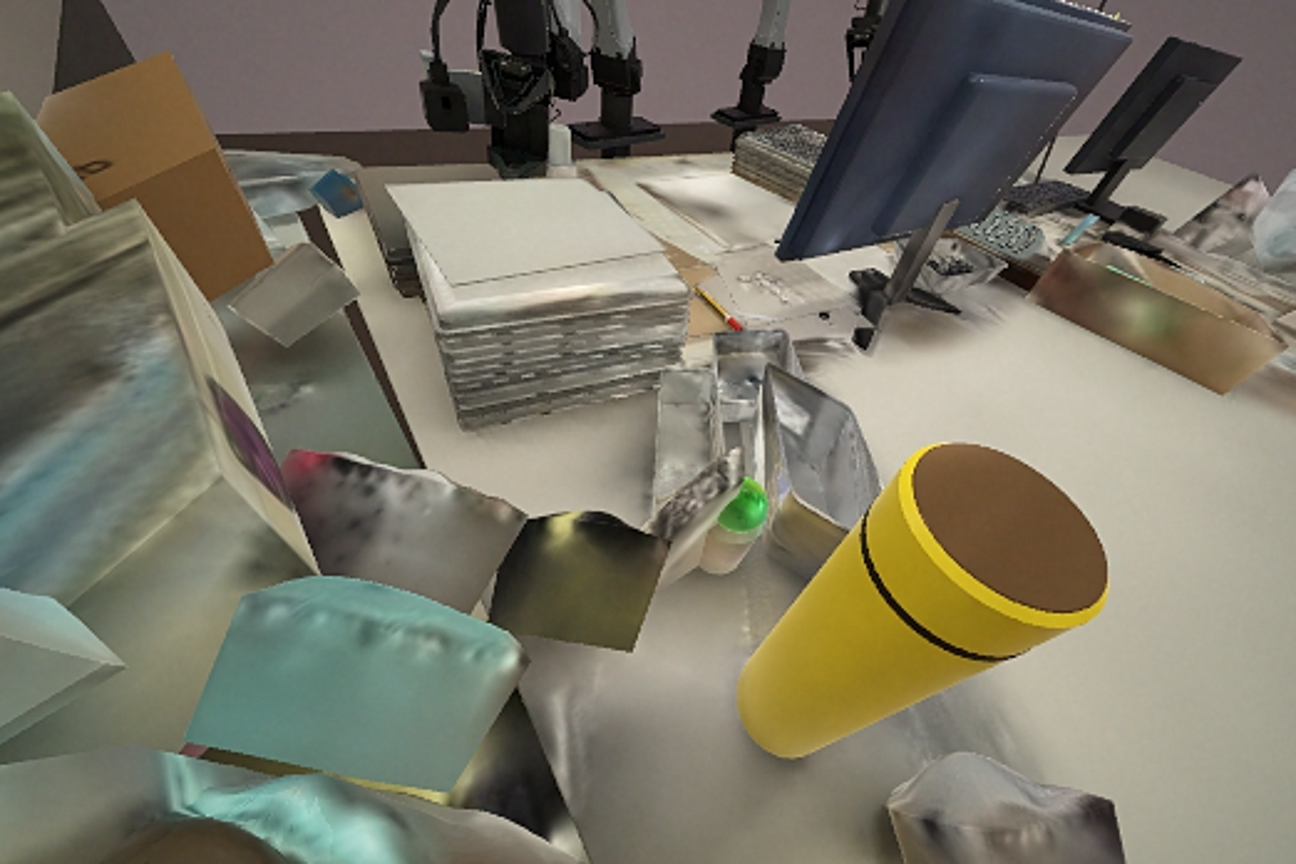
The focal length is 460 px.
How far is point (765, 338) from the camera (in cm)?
53.0
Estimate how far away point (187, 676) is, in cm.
16.5
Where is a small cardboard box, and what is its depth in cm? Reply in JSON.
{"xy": [1163, 316], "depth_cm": 67.1}
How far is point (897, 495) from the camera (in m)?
0.14
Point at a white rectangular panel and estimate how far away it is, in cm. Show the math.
Pixel: (492, 229)
Edges: (417, 235), (642, 227)
Size in pixels = √((642 − 417)² + (235 − 227)²) = 225 px
True size ≈ 19.8 cm
Distance from the camera = focal length × true size / size in pixels = 460 × 19.8 / 225 = 40.5 cm
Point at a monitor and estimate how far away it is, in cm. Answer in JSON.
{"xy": [1024, 60], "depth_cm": 47.0}
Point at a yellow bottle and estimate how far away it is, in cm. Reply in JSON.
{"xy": [989, 554], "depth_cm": 12.4}
